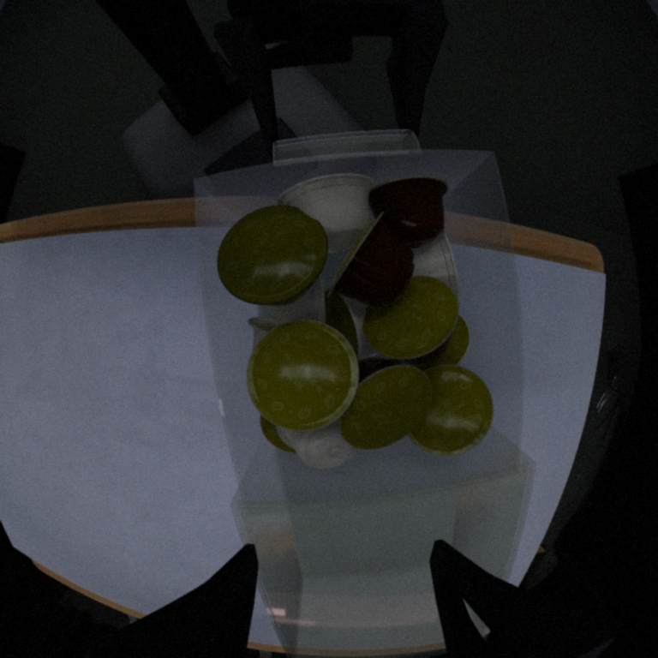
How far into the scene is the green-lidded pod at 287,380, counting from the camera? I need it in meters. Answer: 0.154 m
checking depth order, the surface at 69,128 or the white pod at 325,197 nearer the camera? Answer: the white pod at 325,197
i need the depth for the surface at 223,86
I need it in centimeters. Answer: 49.9 cm
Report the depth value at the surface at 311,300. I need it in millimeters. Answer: 181 mm
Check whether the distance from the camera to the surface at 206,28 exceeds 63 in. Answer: no
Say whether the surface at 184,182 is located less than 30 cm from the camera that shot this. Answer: no
